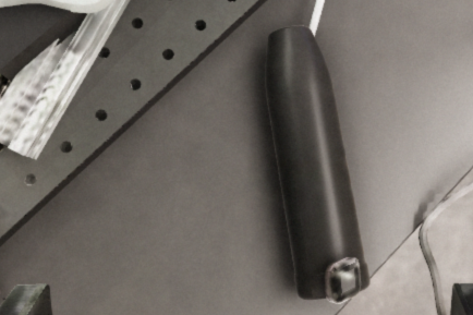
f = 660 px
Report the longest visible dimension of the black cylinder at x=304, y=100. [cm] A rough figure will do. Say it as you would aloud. fifteen centimetres
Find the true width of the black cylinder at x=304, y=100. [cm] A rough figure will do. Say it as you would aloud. four centimetres
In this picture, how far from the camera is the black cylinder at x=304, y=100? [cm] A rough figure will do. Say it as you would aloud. thirty-six centimetres
